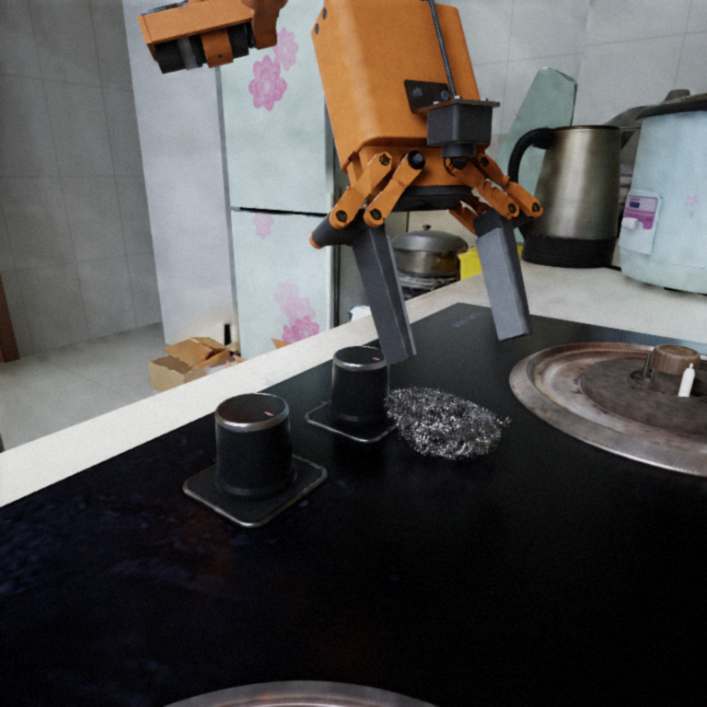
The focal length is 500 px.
- Determine the distance from the black control knob located at (258, 471) to the kettle located at (564, 189).
- approx. 80.3cm
- Need to know how much deeper the kettle located at (564, 189) is than the black control knob located at (258, 471).
- approx. 61.1cm
- Looking at this photo, what's the depth of the spot at pixel (674, 152)?
- approx. 65.7cm
- Distance, the spot at pixel (171, 61) to the spot at pixel (54, 538)?
- approx. 53.2cm
